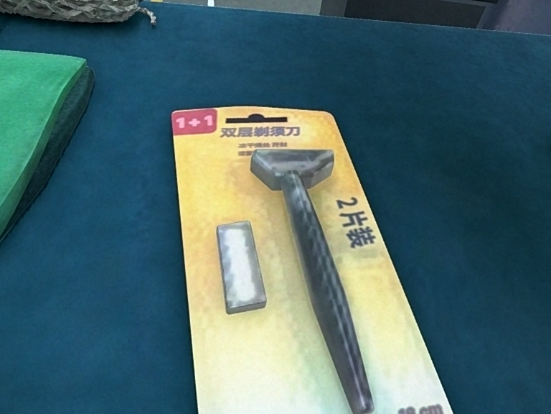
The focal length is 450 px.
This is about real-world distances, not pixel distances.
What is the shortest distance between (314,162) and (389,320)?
8.7 cm

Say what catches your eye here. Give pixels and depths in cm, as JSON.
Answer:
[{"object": "yellow razor package", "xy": [328, 344], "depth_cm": 17.2}]

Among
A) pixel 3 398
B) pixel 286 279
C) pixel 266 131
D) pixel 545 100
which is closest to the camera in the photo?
pixel 3 398

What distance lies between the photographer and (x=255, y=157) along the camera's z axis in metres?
0.228

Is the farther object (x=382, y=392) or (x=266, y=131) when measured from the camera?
(x=266, y=131)

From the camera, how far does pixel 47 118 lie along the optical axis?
0.230m

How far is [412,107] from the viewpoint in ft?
1.004

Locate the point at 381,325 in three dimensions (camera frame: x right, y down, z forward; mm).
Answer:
(44, 49, 186)

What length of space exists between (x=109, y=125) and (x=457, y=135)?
21.4cm

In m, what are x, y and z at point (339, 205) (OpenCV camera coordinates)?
(0.033, -0.001, 0.229)

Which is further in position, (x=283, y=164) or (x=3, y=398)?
(x=283, y=164)

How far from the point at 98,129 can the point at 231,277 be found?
12.6cm

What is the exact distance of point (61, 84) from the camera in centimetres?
25.1

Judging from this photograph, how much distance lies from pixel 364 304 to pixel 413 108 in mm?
166

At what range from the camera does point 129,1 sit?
0.309m

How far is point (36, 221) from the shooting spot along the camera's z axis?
0.692 ft

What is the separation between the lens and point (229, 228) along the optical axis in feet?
0.671

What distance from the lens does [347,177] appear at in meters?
0.243
